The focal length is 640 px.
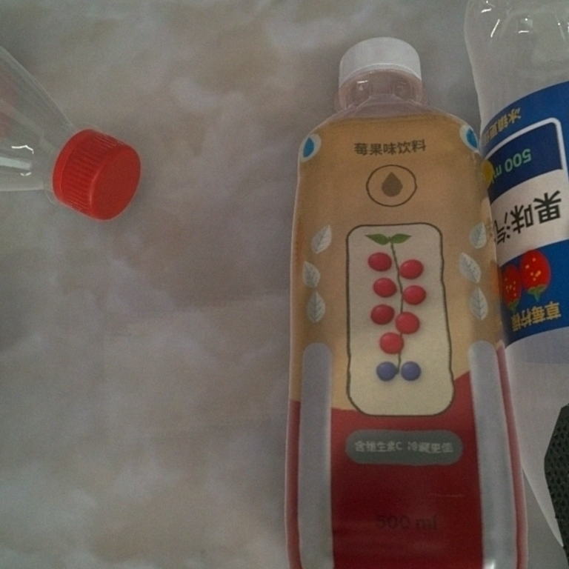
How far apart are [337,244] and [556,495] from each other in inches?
4.23

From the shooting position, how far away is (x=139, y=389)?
241mm

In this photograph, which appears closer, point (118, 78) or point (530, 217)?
point (530, 217)

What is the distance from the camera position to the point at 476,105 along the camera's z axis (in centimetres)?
26.6

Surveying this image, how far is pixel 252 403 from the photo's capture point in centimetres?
23.5

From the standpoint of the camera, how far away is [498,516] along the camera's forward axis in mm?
154

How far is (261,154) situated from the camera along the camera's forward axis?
26.9 centimetres

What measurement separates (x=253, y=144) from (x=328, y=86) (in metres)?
0.04

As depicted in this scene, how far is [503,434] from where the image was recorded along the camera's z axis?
16.2cm

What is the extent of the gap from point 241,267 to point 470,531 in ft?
0.44

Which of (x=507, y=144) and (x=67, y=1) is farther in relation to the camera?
(x=67, y=1)

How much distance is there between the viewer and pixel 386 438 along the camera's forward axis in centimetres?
16.2

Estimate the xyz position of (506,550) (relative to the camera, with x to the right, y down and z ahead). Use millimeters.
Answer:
(53, 63, 152)

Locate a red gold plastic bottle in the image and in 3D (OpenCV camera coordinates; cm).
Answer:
[371,237], at (2.5, -1.4, 18.5)

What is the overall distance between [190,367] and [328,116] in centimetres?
12.0

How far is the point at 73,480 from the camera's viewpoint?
23.3cm

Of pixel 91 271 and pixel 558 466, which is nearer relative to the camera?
pixel 558 466

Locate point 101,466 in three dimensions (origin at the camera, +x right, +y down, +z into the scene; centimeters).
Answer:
(-6.7, 6.6, 23.3)
